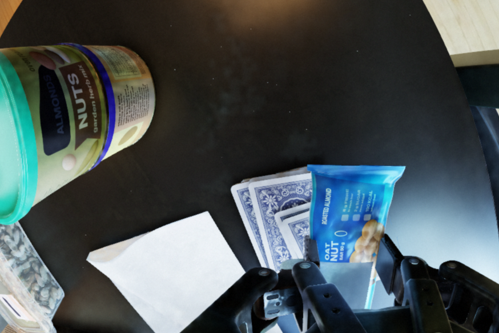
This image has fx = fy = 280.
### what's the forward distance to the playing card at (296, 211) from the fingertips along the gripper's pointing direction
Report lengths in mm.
~44 millimeters

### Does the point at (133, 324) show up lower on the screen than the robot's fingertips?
yes

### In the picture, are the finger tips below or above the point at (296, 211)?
below

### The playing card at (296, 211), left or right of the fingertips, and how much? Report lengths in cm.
left: 3.0 centimeters

